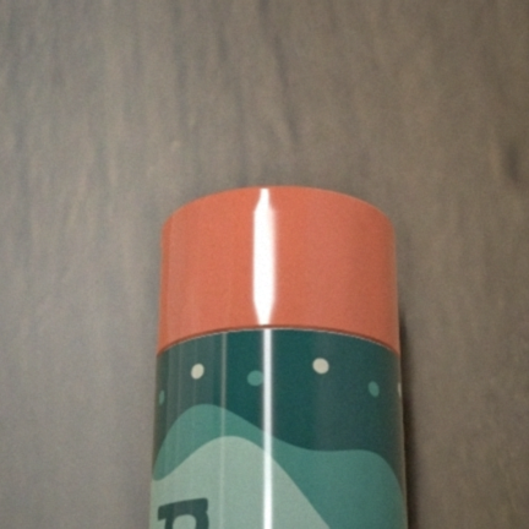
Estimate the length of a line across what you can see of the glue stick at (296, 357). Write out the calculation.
Actual span ≈ 2.6 cm
Opposite edges: (156, 357), (400, 357)
Span in the image = 400 - 156 = 244 px
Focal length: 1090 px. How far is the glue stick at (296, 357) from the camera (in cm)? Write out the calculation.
Depth = focal length · actual span / span in the image = 1090 · 2.6 / 244 = 11.6 cm
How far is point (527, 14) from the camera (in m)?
0.15
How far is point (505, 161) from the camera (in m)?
0.14
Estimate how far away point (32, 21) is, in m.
0.15
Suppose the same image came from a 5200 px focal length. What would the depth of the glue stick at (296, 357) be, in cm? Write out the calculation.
Depth = focal length · actual span / span in the image = 5200 · 2.6 / 244 = 55.4 cm
